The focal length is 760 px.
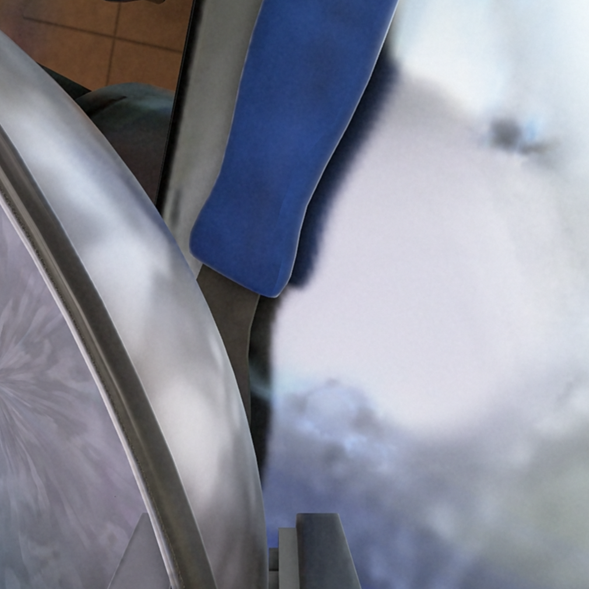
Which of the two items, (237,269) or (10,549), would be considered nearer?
(10,549)

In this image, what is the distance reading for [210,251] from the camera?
0.199m

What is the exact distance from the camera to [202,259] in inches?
8.00

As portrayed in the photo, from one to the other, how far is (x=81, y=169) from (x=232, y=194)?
12.4cm

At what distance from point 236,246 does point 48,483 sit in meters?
0.078

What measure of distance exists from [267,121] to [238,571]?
0.431 ft

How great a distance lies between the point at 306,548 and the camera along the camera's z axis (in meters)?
0.077

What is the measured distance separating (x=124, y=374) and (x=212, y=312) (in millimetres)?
160

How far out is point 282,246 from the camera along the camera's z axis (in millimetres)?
192

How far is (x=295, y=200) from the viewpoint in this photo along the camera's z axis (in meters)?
0.189

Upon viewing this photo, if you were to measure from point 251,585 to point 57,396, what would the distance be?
7.1 centimetres

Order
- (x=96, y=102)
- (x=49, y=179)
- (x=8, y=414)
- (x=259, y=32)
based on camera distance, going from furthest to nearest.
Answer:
(x=96, y=102), (x=259, y=32), (x=8, y=414), (x=49, y=179)

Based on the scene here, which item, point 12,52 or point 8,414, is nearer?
point 12,52

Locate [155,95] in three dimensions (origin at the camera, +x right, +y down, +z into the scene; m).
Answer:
(-0.078, -0.113, 0.425)

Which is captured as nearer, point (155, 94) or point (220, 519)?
point (220, 519)

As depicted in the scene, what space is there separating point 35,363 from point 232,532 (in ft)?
0.249

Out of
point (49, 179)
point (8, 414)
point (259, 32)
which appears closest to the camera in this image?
point (49, 179)

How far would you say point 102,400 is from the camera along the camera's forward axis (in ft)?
0.419

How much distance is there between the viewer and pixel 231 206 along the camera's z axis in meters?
0.193

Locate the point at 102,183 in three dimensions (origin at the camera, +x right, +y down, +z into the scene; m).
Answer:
(-0.019, -0.011, 0.072)

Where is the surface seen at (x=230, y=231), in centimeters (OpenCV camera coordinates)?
(-1.7, -1.6, 19.5)

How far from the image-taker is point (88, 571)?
0.140 meters

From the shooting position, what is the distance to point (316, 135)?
0.181m
